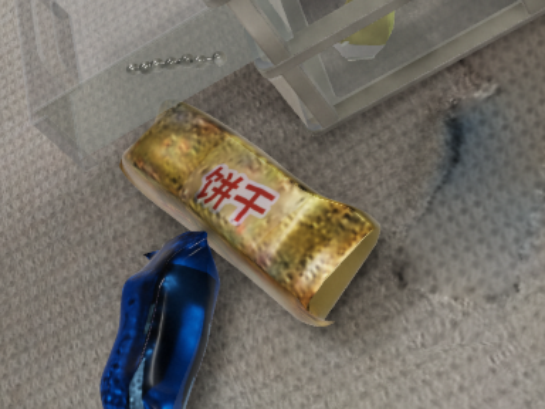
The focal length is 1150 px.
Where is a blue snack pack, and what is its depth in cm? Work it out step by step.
Pixel: (171, 293)
Edge pixels: (120, 312), (209, 333)
Apparent size = sqrt((209 - 120)**2 + (333 - 312)**2) = 91 px
Physical size ~ 5.0 cm
Distance = focal length * physical size / apparent size = 1150 * 5.0 / 91 = 63.2 cm
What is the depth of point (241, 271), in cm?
65.1
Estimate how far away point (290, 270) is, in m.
0.58
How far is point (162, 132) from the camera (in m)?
0.67
